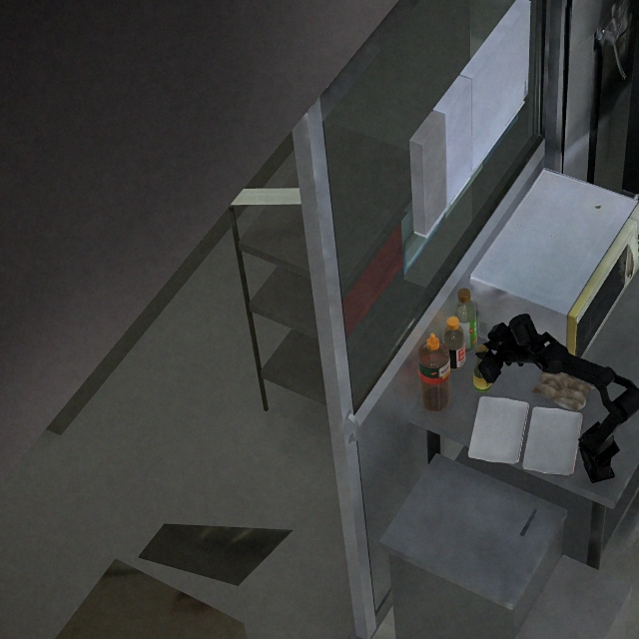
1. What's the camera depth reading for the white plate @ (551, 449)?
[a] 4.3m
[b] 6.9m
a
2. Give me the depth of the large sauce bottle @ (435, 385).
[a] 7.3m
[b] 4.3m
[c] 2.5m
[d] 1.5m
b
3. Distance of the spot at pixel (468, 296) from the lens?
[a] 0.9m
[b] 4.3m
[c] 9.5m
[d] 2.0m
b
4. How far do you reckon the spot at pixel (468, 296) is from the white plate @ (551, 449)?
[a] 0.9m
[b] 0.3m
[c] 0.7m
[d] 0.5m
d
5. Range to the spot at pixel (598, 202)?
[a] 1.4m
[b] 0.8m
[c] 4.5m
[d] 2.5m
c
